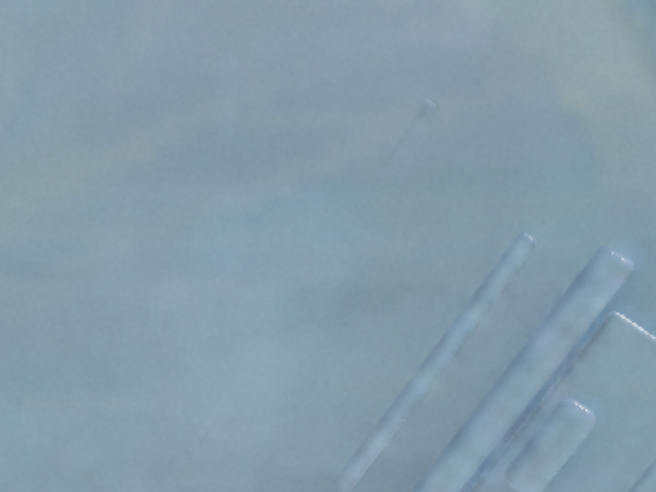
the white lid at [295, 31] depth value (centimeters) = 8.8
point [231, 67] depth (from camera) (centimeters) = 8.9
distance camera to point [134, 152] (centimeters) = 9.1
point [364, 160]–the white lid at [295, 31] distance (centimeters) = 1.0
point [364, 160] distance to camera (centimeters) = 9.1
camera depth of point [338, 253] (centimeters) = 9.3
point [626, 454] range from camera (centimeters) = 9.6
